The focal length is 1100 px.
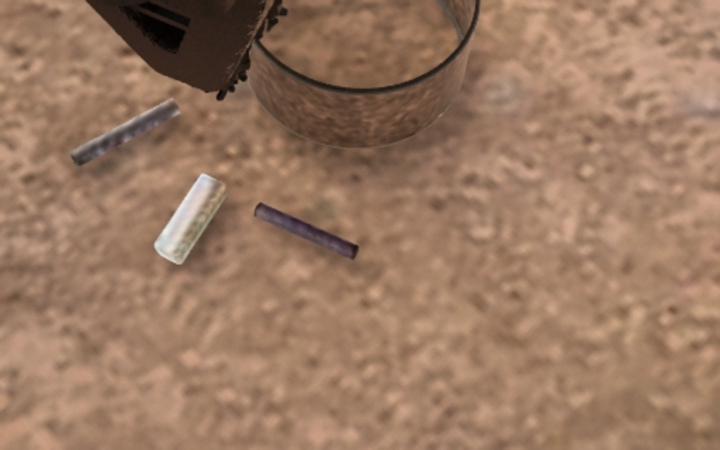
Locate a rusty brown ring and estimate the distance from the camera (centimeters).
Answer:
[363,117], 26.6 centimeters

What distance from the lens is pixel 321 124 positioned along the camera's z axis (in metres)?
0.272

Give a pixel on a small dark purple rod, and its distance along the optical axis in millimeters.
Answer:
(300, 225), 267 millimeters

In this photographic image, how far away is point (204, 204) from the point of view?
267 millimetres

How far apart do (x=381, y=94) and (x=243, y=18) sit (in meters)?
0.104

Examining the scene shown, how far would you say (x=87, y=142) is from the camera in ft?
0.913

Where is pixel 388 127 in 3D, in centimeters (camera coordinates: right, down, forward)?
(0.7, -2.4, 27.3)

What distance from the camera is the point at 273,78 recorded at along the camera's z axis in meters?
0.265

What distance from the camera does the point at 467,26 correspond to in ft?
0.951

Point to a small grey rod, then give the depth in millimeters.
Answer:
(161,111), 281 millimeters

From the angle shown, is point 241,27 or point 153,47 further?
point 153,47

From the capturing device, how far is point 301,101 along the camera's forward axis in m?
0.266

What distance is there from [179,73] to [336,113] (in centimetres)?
6.7

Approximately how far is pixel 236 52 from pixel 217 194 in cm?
9.0

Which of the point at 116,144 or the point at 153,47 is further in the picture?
the point at 116,144

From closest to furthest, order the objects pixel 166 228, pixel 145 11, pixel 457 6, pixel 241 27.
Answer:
pixel 241 27
pixel 145 11
pixel 166 228
pixel 457 6

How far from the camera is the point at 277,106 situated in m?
0.275

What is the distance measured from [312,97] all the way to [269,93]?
0.016 m

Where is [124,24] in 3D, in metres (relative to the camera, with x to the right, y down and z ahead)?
(-0.041, -0.035, 0.194)

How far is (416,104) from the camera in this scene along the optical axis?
0.881 ft
